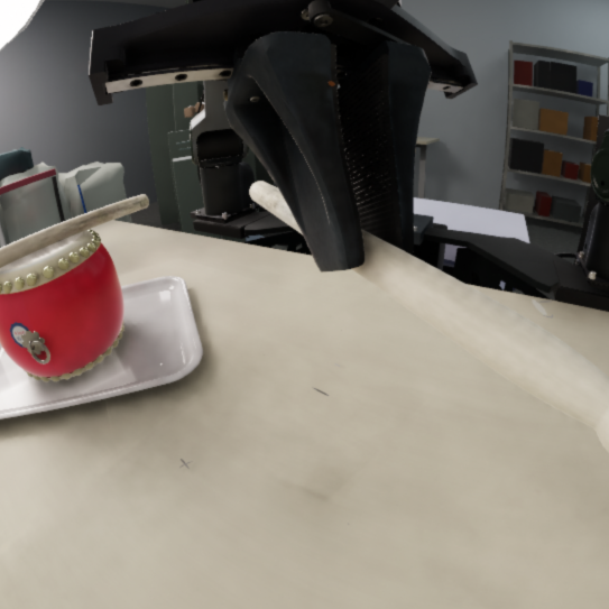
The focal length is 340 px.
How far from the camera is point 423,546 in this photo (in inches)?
5.36

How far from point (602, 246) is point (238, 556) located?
1.409ft

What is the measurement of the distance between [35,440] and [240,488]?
0.563 feet

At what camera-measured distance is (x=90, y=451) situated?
192 millimetres

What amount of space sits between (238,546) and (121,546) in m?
0.068

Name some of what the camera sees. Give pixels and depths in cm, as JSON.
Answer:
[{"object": "red drum", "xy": [63, 338], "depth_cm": 21.7}, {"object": "wooden drumstick", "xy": [435, 300], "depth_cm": 7.9}]

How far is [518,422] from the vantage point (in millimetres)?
192

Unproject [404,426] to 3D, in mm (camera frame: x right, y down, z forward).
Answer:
(64, 83, 208)

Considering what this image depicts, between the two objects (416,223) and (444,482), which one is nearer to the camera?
(444,482)

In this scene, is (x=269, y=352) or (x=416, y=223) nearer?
(x=269, y=352)

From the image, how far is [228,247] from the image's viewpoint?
50.1 centimetres

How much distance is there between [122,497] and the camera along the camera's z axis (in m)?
0.165

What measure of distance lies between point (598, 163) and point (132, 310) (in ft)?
1.781

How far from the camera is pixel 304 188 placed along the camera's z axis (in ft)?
0.350

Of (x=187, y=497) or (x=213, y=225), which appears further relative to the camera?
(x=213, y=225)

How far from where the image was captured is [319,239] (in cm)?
10.9

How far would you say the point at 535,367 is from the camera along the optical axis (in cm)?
5.6

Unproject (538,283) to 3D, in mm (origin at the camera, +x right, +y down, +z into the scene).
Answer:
(263, -17, 315)
